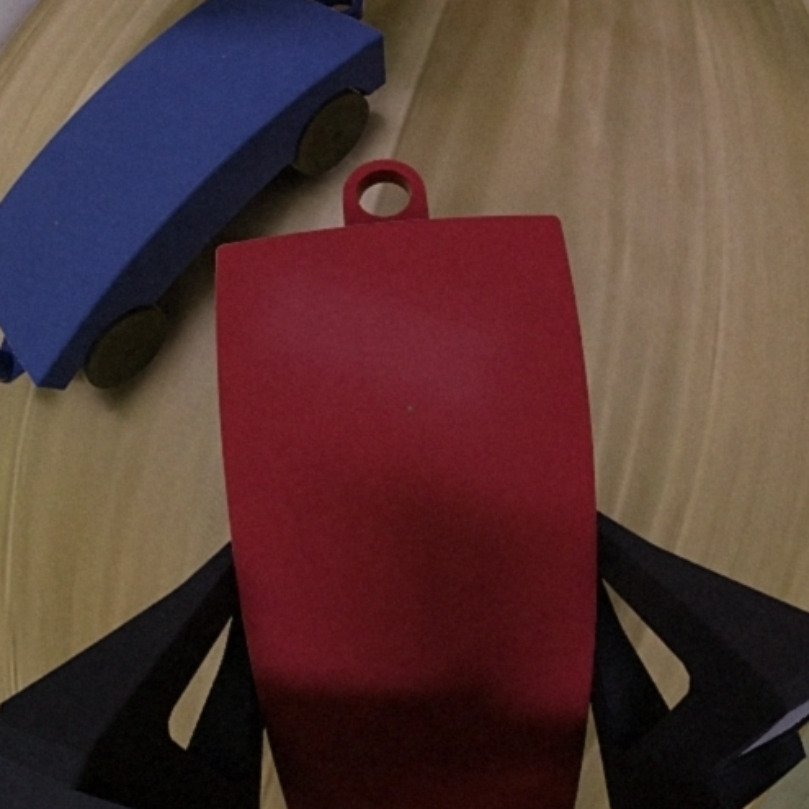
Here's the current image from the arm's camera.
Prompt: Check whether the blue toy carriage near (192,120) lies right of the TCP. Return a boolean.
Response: False

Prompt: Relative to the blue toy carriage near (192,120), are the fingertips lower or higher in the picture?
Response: Lower

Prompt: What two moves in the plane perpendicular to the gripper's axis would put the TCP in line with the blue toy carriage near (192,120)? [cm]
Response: 6.2 left and 9.9 up

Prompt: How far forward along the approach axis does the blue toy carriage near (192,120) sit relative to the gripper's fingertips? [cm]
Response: 5.7

